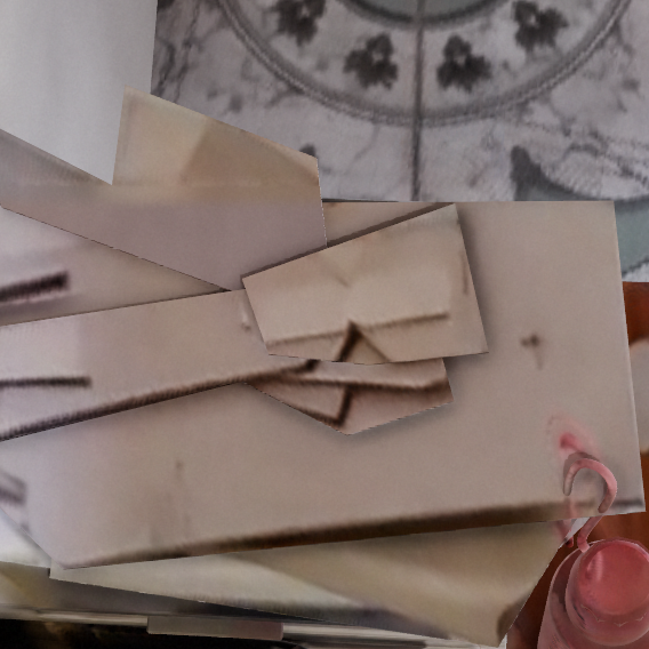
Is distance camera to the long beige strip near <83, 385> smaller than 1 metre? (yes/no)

no

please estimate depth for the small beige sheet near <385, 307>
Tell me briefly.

The camera is 1.74 metres from the small beige sheet near <385, 307>.

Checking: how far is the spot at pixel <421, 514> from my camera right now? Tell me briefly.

It's 1.72 metres away.

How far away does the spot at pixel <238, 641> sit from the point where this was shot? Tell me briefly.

1.80 metres, roughly.

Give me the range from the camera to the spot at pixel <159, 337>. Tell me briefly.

1.75 metres or so.

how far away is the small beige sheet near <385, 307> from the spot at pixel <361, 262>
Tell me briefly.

About 0.03 metres apart.

